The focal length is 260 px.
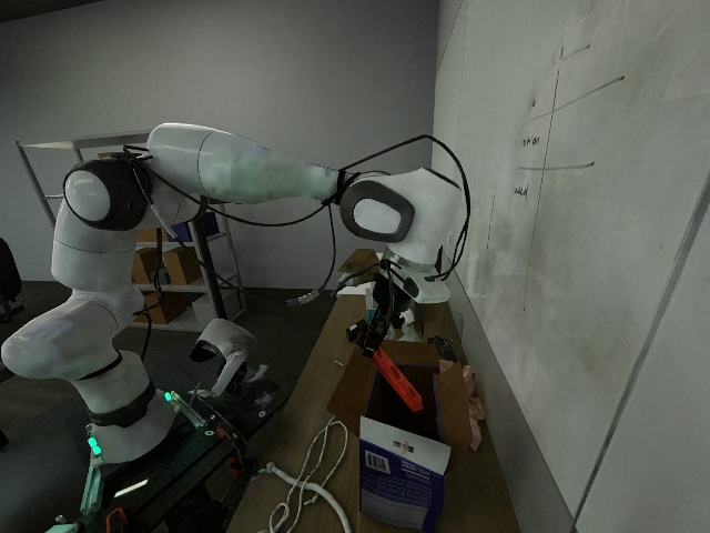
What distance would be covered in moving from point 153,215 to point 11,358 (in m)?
0.327

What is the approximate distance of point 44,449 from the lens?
0.686m

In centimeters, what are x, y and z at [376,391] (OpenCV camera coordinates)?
(6.0, 34.7, 71.9)

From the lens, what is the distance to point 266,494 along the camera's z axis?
0.642 m

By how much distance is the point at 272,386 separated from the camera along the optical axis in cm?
84.2

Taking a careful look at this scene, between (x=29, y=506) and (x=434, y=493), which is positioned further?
(x=29, y=506)

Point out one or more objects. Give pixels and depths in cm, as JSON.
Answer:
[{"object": "thin white rope", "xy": [283, 520], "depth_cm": 58.0}, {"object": "thick white rope", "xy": [336, 508], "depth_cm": 59.6}]

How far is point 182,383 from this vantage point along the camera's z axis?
86.3cm

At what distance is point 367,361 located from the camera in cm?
71.1

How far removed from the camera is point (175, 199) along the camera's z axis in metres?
0.443

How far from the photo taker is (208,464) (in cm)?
62.6

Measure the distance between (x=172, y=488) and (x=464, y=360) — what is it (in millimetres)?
975

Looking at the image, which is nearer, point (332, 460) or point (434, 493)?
point (434, 493)

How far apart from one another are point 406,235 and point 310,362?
861 mm

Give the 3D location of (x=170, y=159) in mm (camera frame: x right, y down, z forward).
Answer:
(-274, -159, 384)

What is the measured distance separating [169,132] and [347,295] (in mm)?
1325

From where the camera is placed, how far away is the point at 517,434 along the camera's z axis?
22.81 inches

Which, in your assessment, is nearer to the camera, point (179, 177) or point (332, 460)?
point (179, 177)
